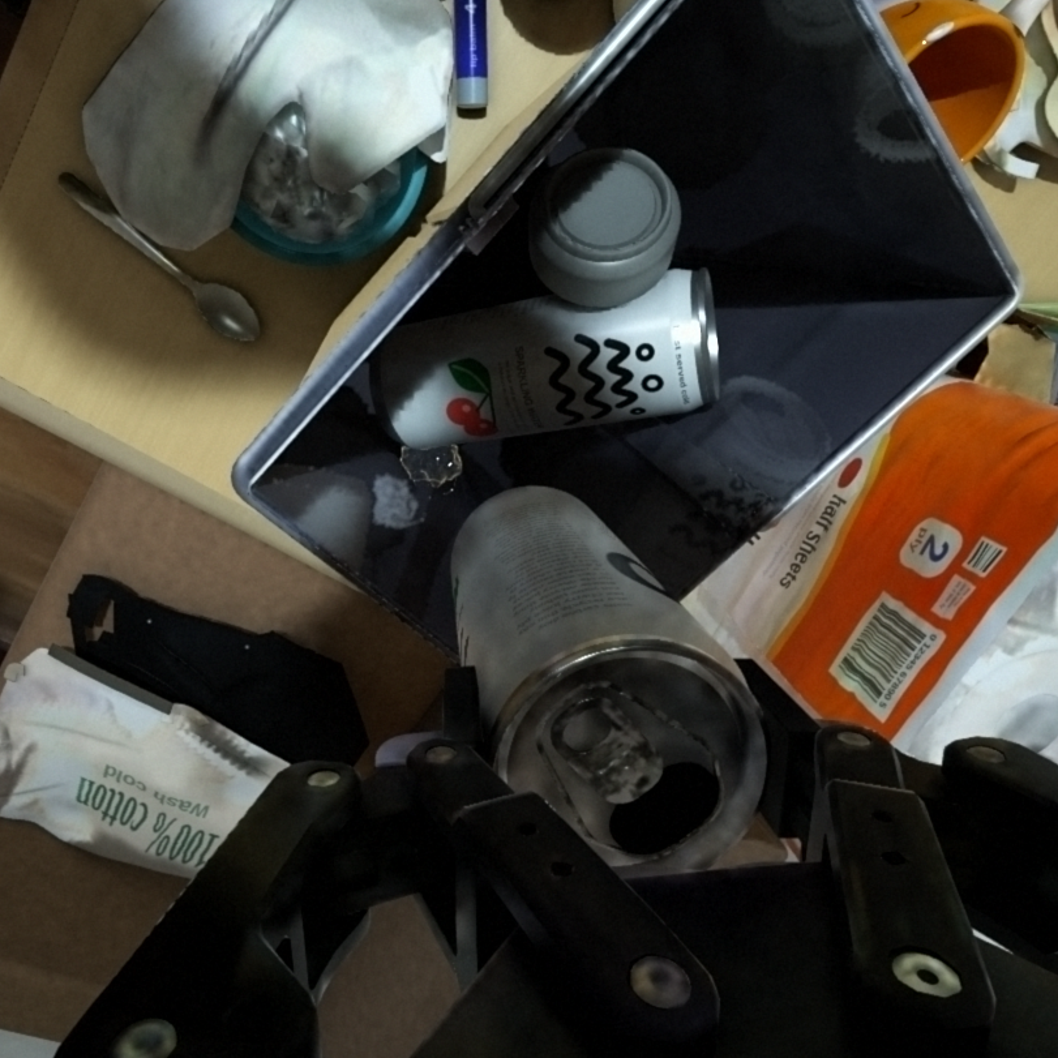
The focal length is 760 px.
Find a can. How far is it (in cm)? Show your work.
Position in the image: (497, 389)
Endpoints: (369, 385), (716, 335)
Span in the image = sqrt((716 - 369)**2 + (385 - 335)**2) = 351 px
True span ~ 14.8 cm
Distance from the camera = focal length * true span / span in the image = 760 * 14.8 / 351 = 32.0 cm
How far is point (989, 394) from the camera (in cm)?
47.1
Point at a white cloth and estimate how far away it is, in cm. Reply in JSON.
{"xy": [342, 9], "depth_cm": 38.4}
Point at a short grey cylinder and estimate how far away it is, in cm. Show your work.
Position in the image: (596, 239)
Endpoints: (604, 146), (604, 306)
Span in the image = 306 - 146 = 160 px
True span ~ 5.8 cm
Distance from the camera = focal length * true span / span in the image = 760 * 5.8 / 160 = 27.6 cm
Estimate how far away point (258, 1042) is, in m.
0.072
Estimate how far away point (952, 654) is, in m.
0.409
